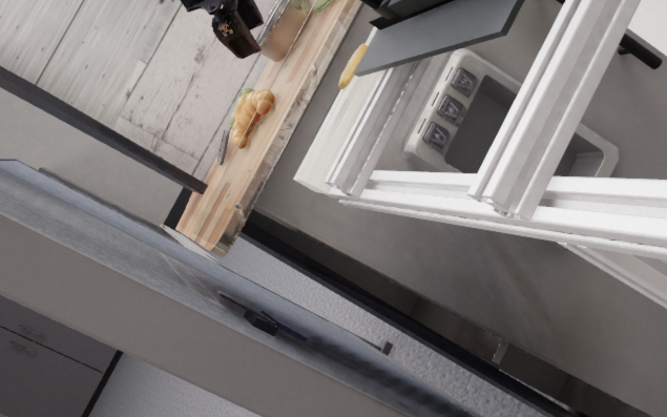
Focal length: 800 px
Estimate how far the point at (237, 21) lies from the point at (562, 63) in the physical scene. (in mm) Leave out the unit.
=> 487
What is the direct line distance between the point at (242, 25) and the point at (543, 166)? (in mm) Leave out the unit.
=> 498
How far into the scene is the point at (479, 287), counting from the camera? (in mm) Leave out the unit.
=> 763
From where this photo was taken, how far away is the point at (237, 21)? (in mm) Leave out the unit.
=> 744
